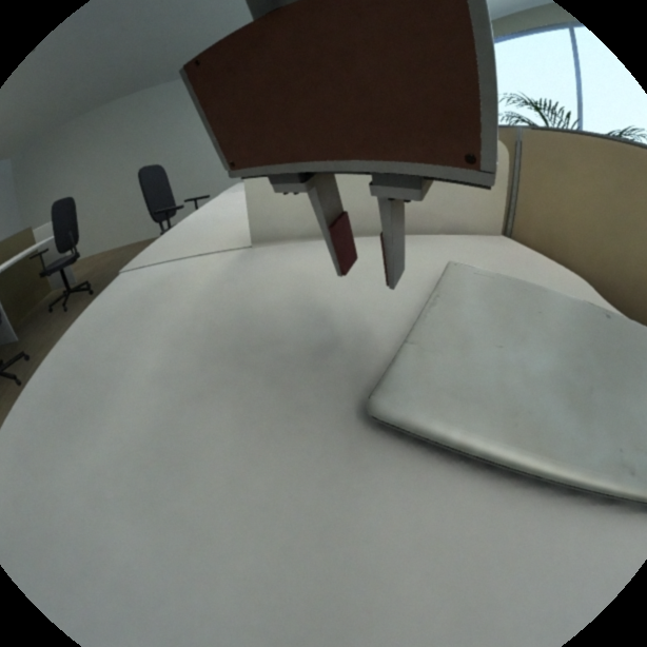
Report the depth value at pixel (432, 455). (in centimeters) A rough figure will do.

The depth is 13 centimetres.

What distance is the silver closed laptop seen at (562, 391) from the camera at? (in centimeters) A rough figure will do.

I'd say 13 centimetres.

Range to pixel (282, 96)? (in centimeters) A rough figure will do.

Roughly 9 centimetres.

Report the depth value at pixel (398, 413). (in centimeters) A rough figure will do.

13 centimetres from the camera.

